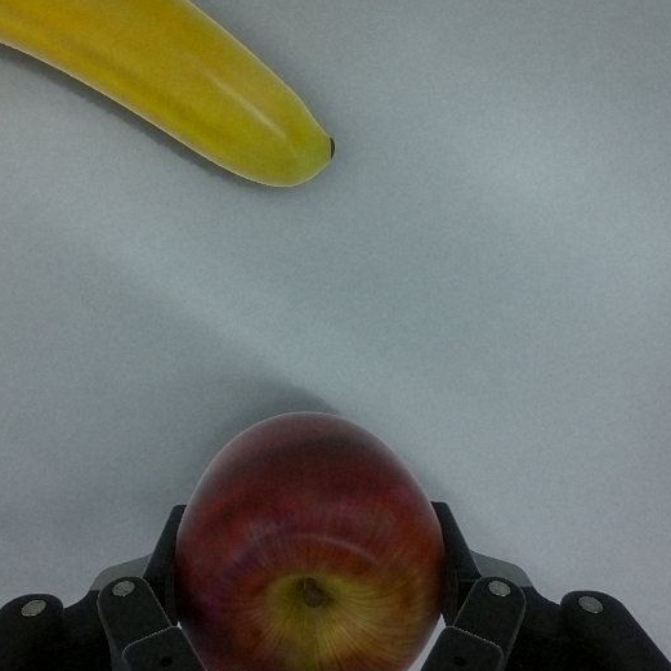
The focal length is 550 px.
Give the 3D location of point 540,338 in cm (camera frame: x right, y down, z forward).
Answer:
(7.4, 0.1, 20.3)

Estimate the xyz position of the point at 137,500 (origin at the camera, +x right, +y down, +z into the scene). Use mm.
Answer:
(-79, 66, 215)

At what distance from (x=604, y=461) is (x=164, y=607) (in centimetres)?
16.8

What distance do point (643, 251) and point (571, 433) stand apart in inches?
2.78

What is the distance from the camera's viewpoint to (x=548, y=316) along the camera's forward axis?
0.659 ft

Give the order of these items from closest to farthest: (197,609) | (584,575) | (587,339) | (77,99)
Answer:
1. (197,609)
2. (77,99)
3. (587,339)
4. (584,575)

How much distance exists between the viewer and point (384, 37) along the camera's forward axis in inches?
6.90

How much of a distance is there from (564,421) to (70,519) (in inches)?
7.79

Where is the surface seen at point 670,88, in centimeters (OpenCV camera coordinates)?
(10.8, -8.0, 18.2)

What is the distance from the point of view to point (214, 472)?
0.502 ft

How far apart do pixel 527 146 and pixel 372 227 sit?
0.057 m

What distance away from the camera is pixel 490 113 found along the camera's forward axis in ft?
0.598

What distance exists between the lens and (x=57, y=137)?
0.588 ft

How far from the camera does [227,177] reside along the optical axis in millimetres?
184

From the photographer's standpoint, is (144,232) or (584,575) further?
(584,575)

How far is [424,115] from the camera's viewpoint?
0.596 ft

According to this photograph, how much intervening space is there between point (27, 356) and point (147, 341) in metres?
0.046

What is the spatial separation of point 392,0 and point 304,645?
0.623ft

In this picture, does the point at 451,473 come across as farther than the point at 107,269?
Yes

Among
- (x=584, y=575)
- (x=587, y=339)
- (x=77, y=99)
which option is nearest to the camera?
(x=77, y=99)

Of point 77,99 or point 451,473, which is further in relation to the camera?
point 451,473

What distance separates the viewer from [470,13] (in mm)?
174

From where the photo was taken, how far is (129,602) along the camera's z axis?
122 mm
